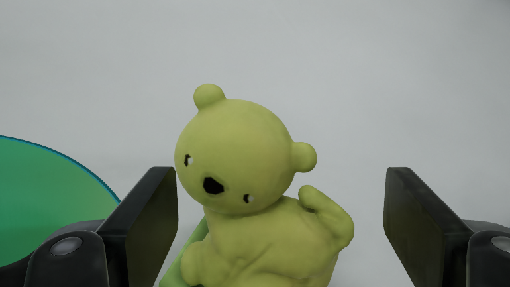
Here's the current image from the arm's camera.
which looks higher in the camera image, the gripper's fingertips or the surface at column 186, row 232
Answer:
the gripper's fingertips
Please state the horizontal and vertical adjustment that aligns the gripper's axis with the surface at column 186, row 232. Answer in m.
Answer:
0.054 left, 0.073 down
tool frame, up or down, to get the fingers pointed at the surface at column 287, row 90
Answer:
down
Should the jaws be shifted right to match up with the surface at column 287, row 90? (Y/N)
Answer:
Y
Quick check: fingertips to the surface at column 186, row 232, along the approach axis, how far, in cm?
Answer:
8.8
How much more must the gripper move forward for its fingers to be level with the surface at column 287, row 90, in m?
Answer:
0.239
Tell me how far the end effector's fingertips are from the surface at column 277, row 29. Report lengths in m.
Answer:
0.346
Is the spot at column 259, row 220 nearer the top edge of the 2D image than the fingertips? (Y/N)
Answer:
N
